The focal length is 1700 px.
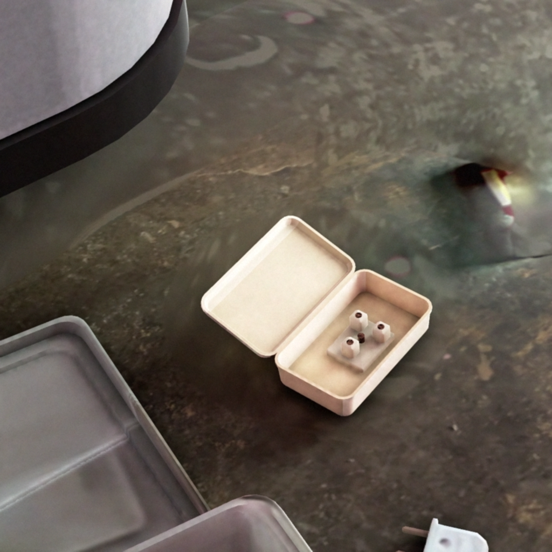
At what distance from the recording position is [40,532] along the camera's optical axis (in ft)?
3.417

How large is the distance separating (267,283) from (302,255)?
1.35 inches

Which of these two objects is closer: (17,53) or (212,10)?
(17,53)

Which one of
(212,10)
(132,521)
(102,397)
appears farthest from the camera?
(212,10)

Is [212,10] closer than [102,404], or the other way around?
[102,404]

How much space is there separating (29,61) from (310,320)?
25.0 centimetres

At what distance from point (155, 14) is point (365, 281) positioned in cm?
24.1

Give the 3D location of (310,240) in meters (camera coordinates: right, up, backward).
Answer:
(0.023, 0.024, -1.150)

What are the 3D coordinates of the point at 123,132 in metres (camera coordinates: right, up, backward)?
(-0.108, 0.101, -1.200)

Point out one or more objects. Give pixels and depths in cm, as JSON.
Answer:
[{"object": "beige hinged box", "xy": [315, 341], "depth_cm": 112.3}]

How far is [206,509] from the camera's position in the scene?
102.8 cm

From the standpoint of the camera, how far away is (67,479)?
1068 mm

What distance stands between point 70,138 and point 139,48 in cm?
8.0

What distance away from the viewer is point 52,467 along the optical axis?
1075 millimetres

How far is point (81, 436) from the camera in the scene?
42.91 inches

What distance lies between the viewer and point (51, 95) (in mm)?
1142

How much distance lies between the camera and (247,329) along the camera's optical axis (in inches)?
43.51

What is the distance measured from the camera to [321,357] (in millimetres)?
1114
